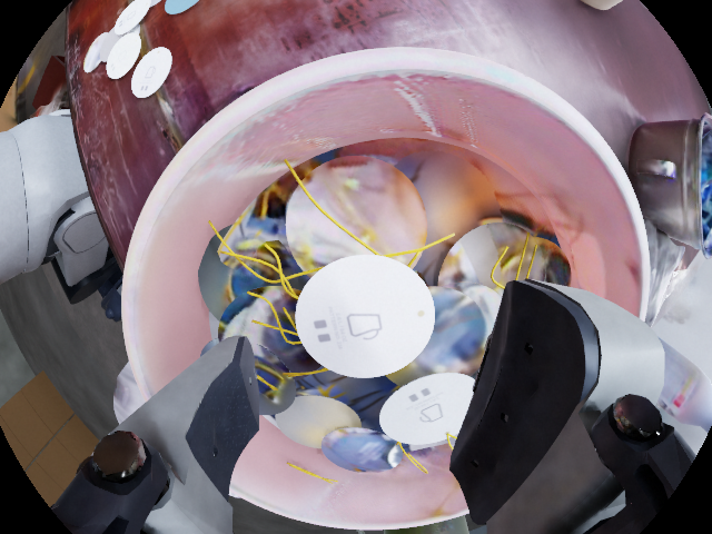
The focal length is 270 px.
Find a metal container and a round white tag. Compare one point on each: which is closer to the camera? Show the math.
Metal container: at (641, 164), depth: about 13.6 cm
Round white tag: at (350, 303), depth: about 9.5 cm
Compare the depths: 9.5 < 13.6
Closer: round white tag
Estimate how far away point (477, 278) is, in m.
0.11
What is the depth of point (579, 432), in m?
0.02
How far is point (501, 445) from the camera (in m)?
0.04
